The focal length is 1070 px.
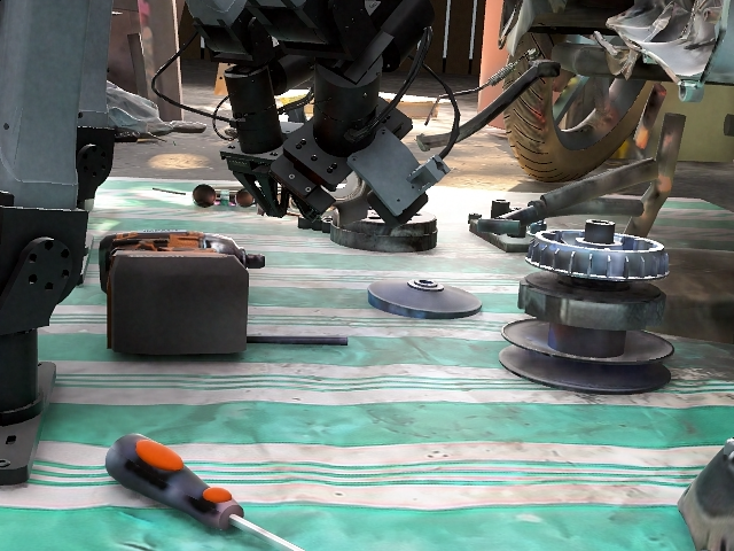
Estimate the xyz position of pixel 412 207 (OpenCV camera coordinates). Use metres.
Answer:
(0.041, -0.062, 0.976)

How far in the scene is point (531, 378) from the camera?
0.872 m

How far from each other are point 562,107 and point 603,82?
0.408ft

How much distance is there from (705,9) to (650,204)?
22.7 centimetres

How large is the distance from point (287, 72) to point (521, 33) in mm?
316

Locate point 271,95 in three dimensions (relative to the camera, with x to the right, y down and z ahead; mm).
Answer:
(-121, -226, 1350)

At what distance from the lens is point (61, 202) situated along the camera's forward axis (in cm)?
69.3

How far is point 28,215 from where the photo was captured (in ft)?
2.210

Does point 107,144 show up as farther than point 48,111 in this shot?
Yes

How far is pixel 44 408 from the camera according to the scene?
72.7cm

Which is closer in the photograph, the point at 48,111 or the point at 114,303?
the point at 48,111

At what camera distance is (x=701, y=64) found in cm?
94.8

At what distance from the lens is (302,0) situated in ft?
2.679

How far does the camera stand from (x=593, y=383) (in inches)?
33.86

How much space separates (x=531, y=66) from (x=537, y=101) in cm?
42.0

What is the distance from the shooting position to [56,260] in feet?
2.253

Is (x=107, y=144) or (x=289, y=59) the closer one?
(x=107, y=144)
